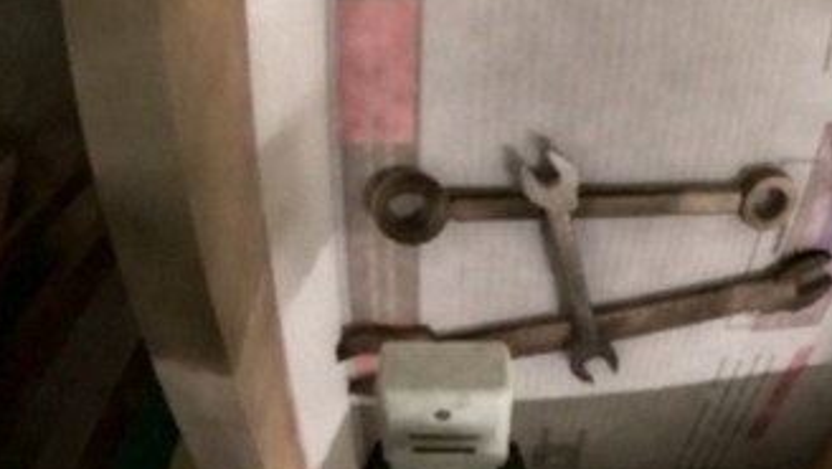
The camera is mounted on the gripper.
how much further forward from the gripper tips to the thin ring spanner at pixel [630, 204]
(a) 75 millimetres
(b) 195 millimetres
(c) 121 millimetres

(a)

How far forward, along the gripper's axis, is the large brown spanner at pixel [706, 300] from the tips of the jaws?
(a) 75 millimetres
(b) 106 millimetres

(a)

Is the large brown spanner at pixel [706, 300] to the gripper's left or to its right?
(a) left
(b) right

(b)

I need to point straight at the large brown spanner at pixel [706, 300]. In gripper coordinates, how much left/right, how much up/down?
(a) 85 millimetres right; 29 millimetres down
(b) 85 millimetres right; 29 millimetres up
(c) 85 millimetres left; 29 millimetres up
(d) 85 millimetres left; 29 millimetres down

(a)

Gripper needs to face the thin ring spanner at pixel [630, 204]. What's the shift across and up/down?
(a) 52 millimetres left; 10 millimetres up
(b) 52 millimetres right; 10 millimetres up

(b)

